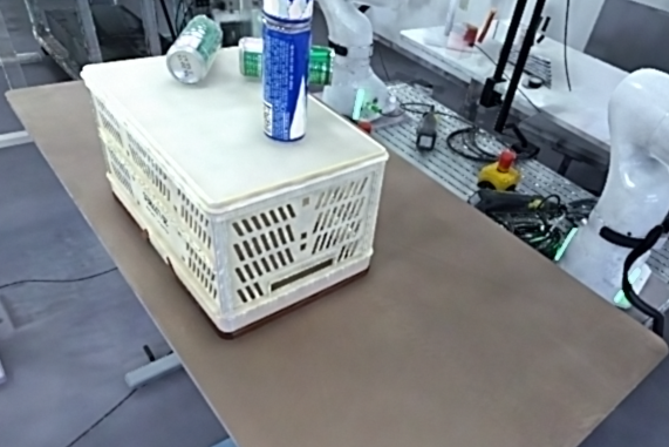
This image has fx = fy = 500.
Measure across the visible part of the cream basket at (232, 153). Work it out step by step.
Physical size ~ 42.8 cm
Edges: (159, 56), (337, 290)
Apparent size = sqrt((337 - 159)**2 + (290 - 56)**2) = 294 px
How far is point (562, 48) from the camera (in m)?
1.82
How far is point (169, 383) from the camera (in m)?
1.58
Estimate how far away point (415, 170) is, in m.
1.02
